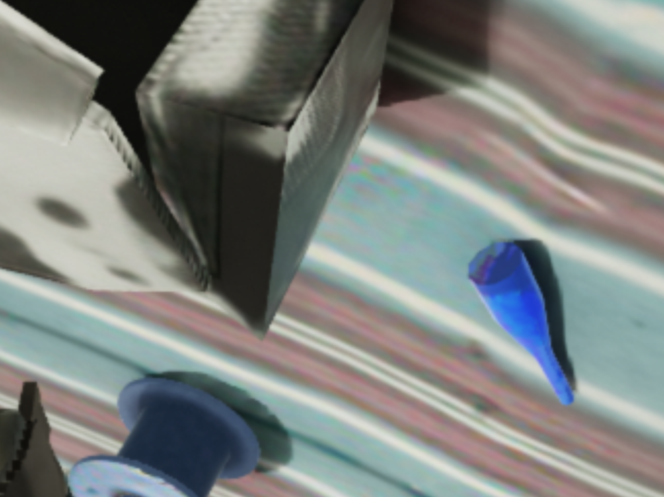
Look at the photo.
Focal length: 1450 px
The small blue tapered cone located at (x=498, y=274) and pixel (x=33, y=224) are 0.07 m apart.
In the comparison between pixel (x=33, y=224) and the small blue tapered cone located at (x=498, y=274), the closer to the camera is pixel (x=33, y=224).
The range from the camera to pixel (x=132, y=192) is 0.15 m.
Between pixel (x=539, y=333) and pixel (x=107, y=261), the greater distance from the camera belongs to pixel (x=539, y=333).
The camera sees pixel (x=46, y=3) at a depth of 0.18 m.
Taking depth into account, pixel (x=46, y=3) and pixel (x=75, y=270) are 0.04 m apart.
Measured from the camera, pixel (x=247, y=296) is 0.17 m away.
